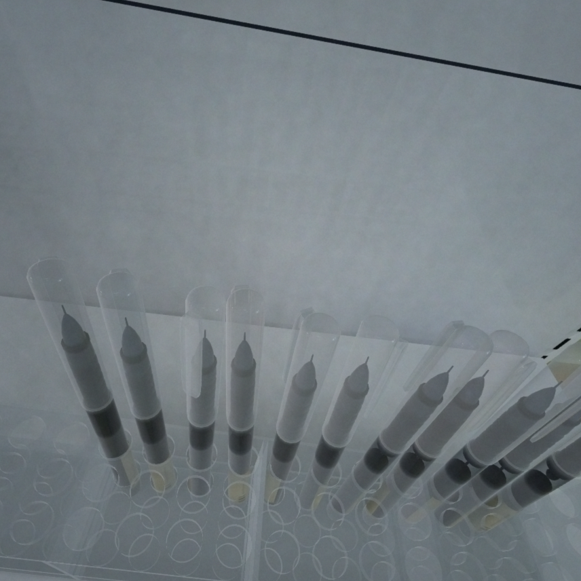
For this image, determine the depth of the spot at pixel 386,173. Tell me briefly.
It's about 180 mm away.

For this image, determine the depth of the spot at pixel 364,162. Tell me briefly.
It's about 175 mm away.

For this image, determine the depth of the standing pen at 49,289. Tell me briefly.
It's about 84 mm away.

For this image, determine the depth of the spot at pixel 445,3. Tell me briefly.
It's about 131 mm away.

For this image, determine the depth of the spot at pixel 233,195. Tell me briefly.
It's about 187 mm away.

For this image, determine the depth of the spot at pixel 384,215. Tell me briefly.
It's about 199 mm away.

What's the distance between the standing pen at 49,289 and the spot at pixel 79,41? Tell me briefly.
Roughly 112 mm.

The spot at pixel 108,218 and the spot at pixel 384,215: distance? Tell me briefly.
155 mm or so.

